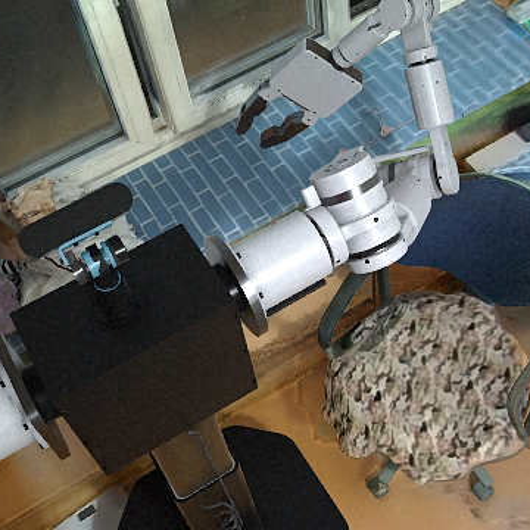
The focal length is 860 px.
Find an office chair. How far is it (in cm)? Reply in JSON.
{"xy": [452, 367], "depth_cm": 222.5}
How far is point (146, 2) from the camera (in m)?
1.79
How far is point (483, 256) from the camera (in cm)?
210.7
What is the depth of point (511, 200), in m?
2.08
